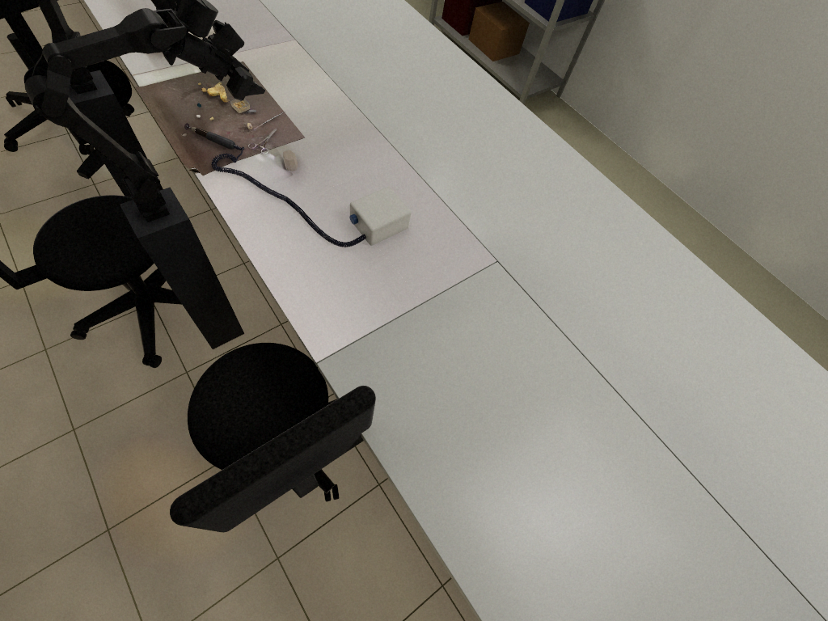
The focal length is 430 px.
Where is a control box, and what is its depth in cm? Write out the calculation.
Location: (382, 216)
Edges: (355, 226), (404, 203)
Apparent size = √((404 − 355)² + (226 − 203)²) = 54 px
True size ≈ 15.6 cm
Depth = focal length × true size / apparent size = 430 × 15.6 / 54 = 124.2 cm
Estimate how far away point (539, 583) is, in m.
0.885
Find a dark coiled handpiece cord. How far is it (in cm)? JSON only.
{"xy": [283, 196], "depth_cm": 128.1}
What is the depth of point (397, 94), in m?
1.617
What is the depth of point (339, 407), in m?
0.818
